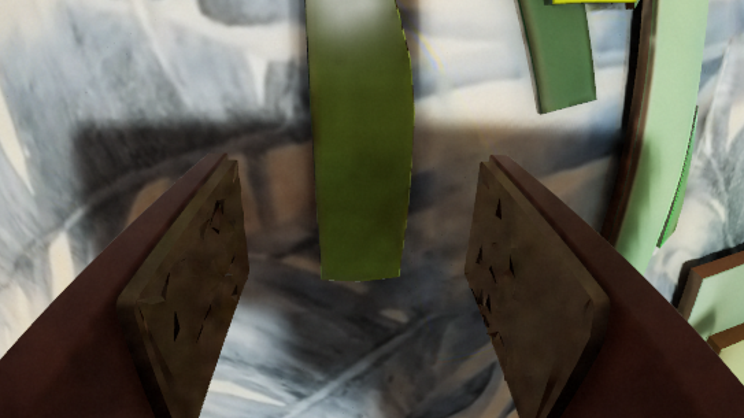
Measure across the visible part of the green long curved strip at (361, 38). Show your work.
True size ≈ 2.0 cm
Endpoints: (307, 41), (405, 36)
Size in pixels = sqrt((405 - 307)^2 + (41 - 36)^2) = 98 px
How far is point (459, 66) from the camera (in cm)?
9.0
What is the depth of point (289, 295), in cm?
11.3
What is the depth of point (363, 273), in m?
0.104
